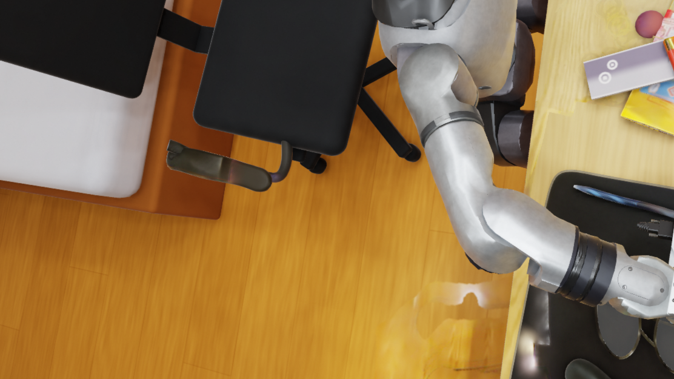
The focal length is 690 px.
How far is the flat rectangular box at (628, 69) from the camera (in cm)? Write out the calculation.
Real size ≈ 5.7 cm
Edge pixels: (624, 50), (634, 89)
Size in pixels = √((634 − 624)² + (89 − 50)²) = 40 px
Distance from the camera = focal length × real size / size in pixels = 690 × 5.7 / 40 = 98.3 cm
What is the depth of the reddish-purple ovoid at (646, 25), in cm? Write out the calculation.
Real size ≈ 3.9 cm
Edge pixels: (641, 36), (655, 10)
Size in pixels = √((655 − 641)² + (36 − 10)²) = 30 px
Distance from the camera = focal length × real size / size in pixels = 690 × 3.9 / 30 = 89.7 cm
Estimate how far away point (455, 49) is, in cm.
75.3
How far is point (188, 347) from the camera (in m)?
2.17
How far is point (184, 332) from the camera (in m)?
2.18
